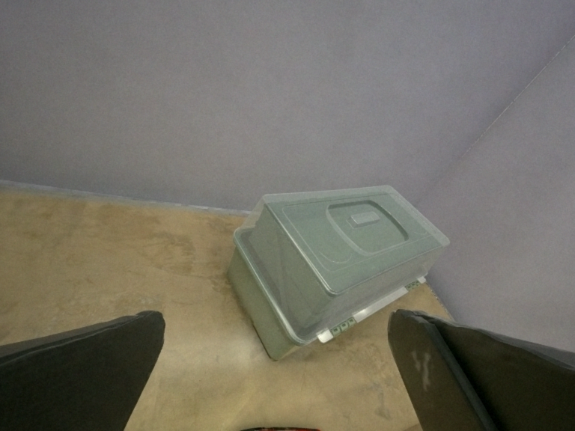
### If I'm looking through this camera, how far away is the grey green storage box seen at (x=311, y=274)? In inches, please.
14.0 inches

### How broad is the grey green storage box seen at (x=311, y=274)? In inches, please.
9.8 inches

